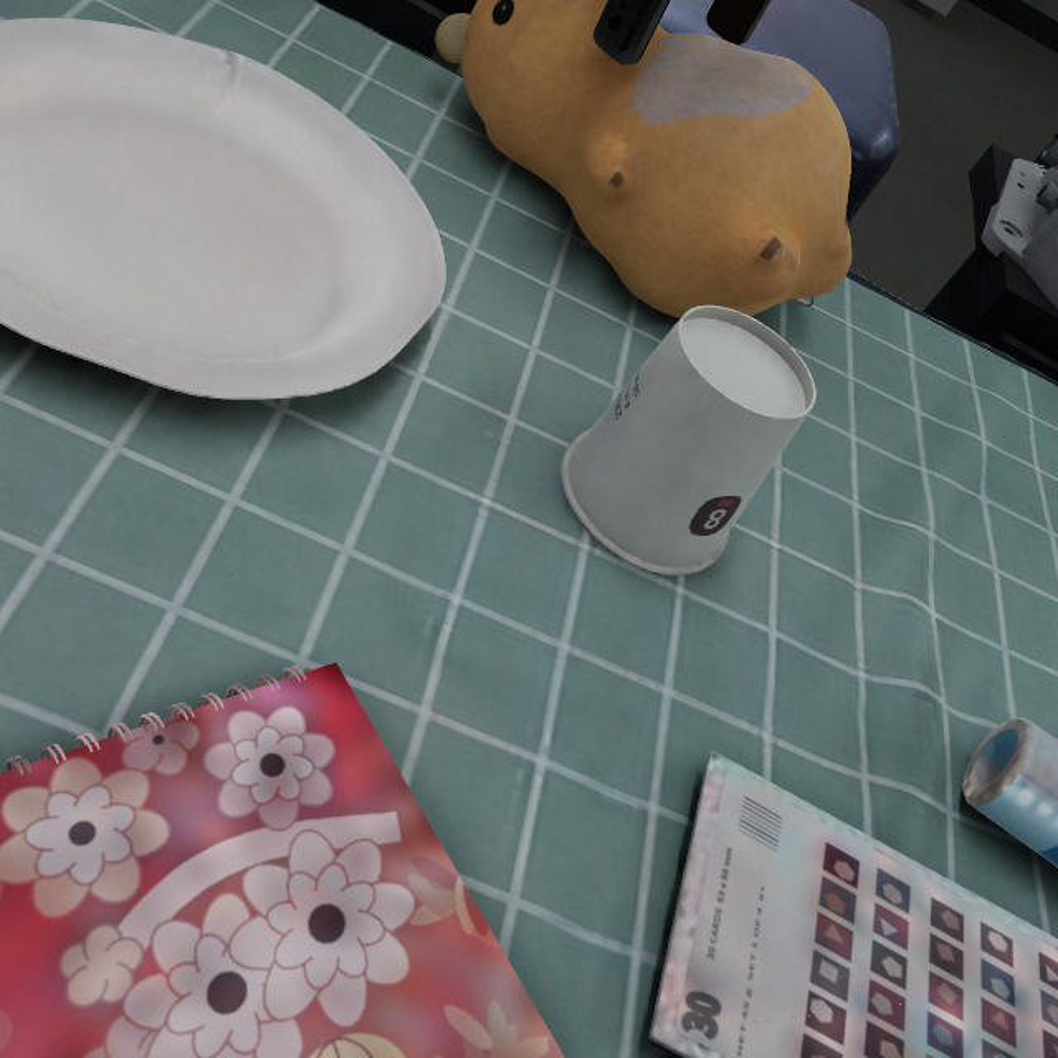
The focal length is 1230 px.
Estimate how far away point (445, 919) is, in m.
0.31
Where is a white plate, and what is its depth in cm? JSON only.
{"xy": [245, 247], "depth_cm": 46.3}
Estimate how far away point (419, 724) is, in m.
0.36
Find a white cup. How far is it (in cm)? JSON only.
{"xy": [703, 389], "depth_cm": 40.3}
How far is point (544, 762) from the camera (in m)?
0.37
